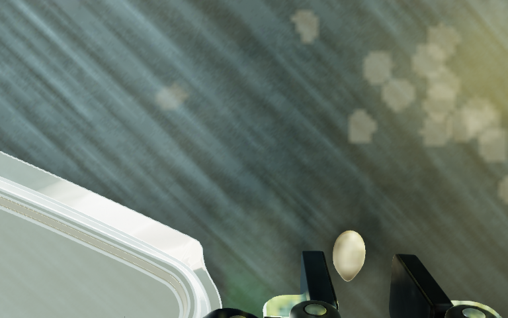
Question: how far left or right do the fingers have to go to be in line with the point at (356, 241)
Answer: 0.3 centimeters to the right

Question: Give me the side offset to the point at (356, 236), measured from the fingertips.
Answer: 0.3 centimeters to the right

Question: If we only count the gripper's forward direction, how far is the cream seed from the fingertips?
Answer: approx. 1.6 centimeters

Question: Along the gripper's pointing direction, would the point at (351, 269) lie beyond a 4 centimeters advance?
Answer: no

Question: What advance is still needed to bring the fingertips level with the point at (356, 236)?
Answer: approx. 1.6 centimeters

